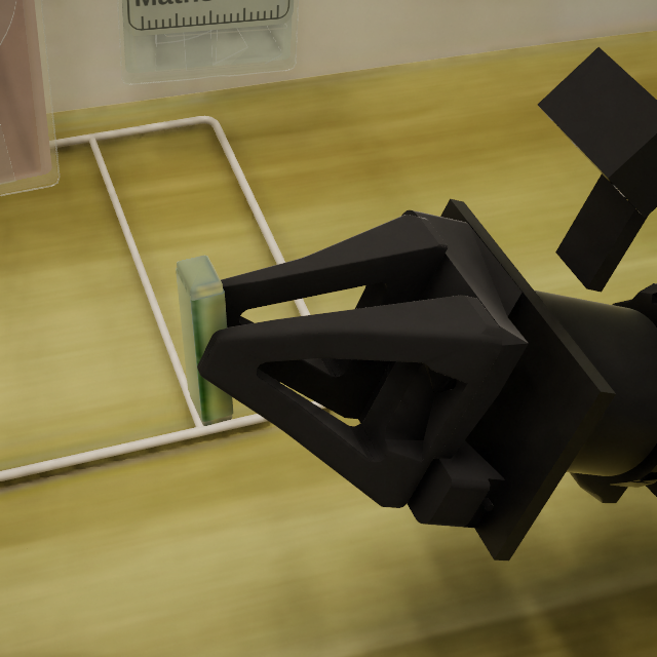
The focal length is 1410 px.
1. From the camera's viewpoint, is point (207, 259) closer in than point (208, 120)?
yes
2. Point (512, 639) nearer to the lens than the eraser located at (205, 300)?
no
3. What's the camera depth reading for point (616, 139)?
about 0.390 meters
4. Does the camera see point (351, 107) at a greater distance than point (55, 619)?
yes
5. What depth does the camera see point (623, 482) at?
about 0.469 meters
6. How much is the distance from point (207, 259) to the eraser located at (205, 300)?
about 0.014 meters
